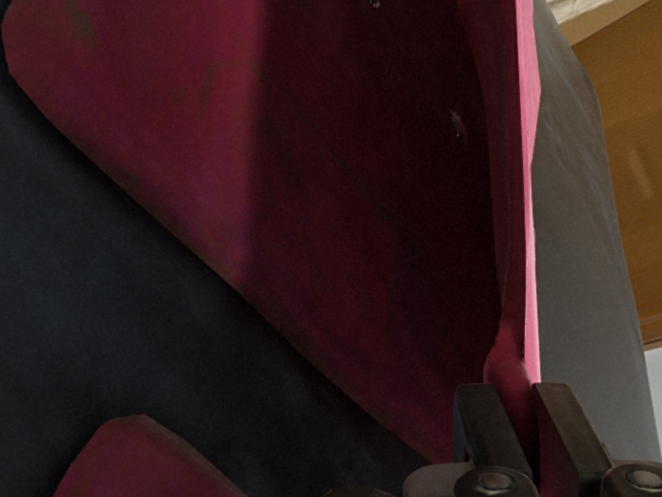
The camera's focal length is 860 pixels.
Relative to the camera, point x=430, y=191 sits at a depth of 41.9 cm.
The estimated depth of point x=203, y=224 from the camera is 25.1 cm.
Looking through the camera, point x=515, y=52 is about 20.2 cm away.
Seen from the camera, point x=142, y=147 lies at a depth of 23.6 cm.
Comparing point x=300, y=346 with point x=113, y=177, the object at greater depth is point x=300, y=346.
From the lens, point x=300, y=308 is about 28.3 cm away.
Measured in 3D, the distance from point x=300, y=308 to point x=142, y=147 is 7.8 cm.
